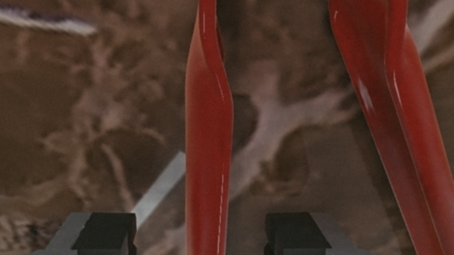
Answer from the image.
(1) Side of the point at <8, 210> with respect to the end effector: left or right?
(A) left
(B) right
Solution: A
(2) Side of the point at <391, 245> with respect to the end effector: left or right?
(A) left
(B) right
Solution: B
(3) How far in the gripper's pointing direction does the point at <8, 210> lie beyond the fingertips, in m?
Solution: 0.007 m
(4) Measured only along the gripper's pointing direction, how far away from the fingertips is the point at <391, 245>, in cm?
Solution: 1.2 cm
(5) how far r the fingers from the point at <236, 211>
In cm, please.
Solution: 1.2 cm
